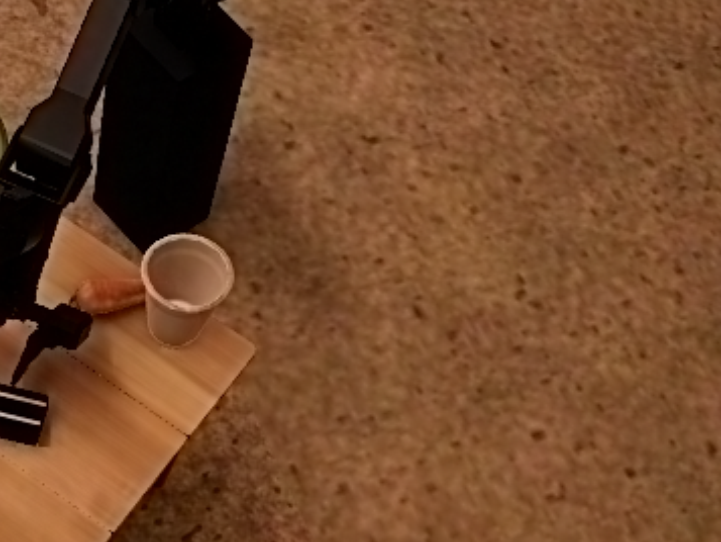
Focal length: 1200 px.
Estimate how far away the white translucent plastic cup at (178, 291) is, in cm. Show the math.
Real size ≈ 9.4 cm
Edges: (145, 291), (229, 291)
Size in the image = 229 - 145 = 84 px
Distance from the camera = focal length · real size / size in the image = 1200 · 9.4 / 84 = 134.3 cm
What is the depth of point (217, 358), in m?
1.44
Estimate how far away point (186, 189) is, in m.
1.92
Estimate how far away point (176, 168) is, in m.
1.84
